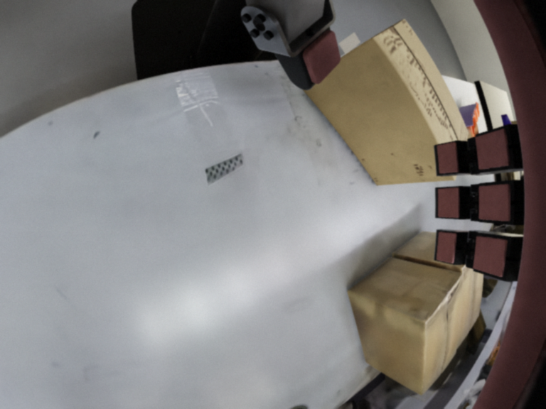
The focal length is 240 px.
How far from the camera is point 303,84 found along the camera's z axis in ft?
0.354

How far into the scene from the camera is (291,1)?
0.062 meters

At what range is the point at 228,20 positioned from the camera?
1.275 ft

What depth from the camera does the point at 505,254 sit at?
0.097 metres

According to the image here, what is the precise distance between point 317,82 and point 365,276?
32.8 centimetres

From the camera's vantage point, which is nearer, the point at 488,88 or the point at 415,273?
the point at 415,273

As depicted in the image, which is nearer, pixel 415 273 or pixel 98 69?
pixel 415 273

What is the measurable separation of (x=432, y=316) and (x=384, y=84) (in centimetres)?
25.9

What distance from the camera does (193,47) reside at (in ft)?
1.995

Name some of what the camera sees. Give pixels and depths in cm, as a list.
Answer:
- taped cardboard box (391, 330): 26.6 cm

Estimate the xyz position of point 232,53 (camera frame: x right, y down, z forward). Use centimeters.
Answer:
(-9.8, -36.3, 49.5)

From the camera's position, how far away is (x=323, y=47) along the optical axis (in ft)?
0.294

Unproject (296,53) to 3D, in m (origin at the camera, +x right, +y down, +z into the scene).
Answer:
(0.010, -0.062, 0.086)

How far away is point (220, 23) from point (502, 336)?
0.997m

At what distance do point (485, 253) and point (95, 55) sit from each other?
4.548 ft

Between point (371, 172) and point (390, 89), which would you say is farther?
point (371, 172)

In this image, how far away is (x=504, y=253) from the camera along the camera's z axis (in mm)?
97

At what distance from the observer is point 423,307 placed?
227 mm
